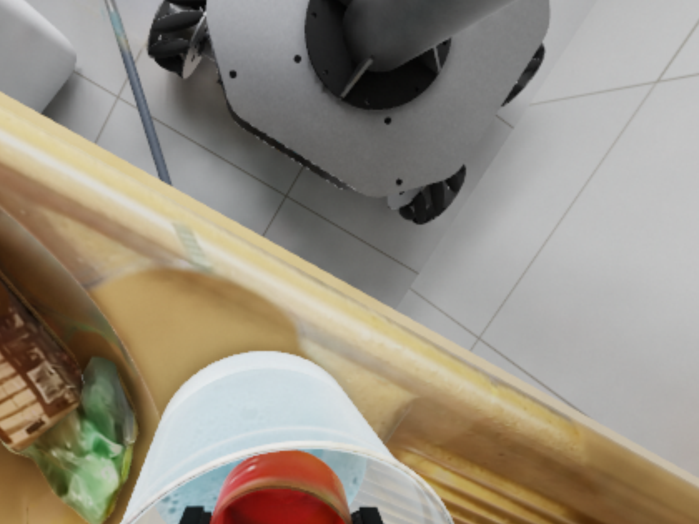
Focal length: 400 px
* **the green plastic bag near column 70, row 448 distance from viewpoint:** 27 centimeters
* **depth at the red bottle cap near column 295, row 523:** 15 centimeters
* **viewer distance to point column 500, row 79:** 76 centimeters
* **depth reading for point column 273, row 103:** 65 centimeters
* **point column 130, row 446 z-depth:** 28 centimeters
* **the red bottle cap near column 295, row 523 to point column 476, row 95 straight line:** 76 centimeters
